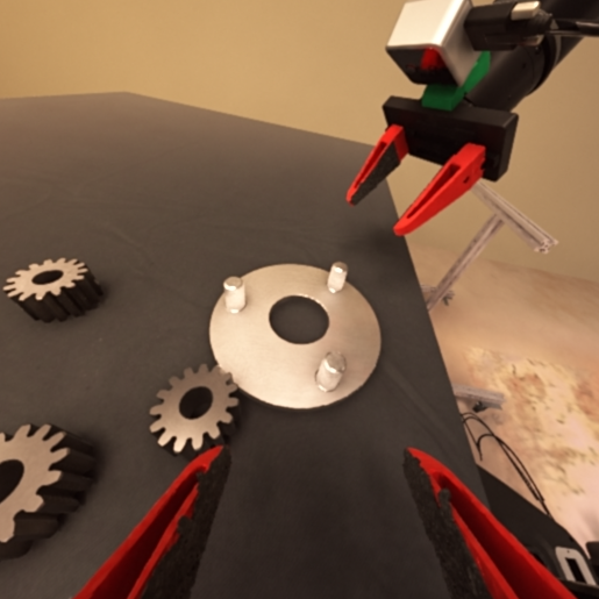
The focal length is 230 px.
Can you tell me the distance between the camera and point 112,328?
6.89 inches

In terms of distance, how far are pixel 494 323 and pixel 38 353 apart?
6.773ft

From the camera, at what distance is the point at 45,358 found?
0.157 metres

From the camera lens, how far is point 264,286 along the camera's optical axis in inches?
8.18

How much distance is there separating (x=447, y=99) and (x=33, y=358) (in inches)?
12.68

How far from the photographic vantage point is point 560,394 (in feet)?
3.944

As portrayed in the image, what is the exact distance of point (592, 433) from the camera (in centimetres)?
108.5

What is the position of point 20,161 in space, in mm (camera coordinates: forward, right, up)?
(328, -387, 201)

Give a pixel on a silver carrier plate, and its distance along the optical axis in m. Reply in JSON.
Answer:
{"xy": [349, 362], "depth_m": 0.167}

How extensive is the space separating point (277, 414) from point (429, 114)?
24.0 cm

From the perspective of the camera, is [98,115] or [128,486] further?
[98,115]

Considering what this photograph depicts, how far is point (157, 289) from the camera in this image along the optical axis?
0.203m

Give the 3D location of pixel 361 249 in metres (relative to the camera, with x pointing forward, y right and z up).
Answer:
(0.281, 0.085, 0.069)

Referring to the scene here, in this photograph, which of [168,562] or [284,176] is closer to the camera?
[168,562]

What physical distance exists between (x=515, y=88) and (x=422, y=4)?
0.094 metres

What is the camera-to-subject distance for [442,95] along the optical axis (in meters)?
0.140

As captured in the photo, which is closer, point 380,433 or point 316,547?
point 316,547

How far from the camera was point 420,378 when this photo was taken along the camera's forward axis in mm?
173
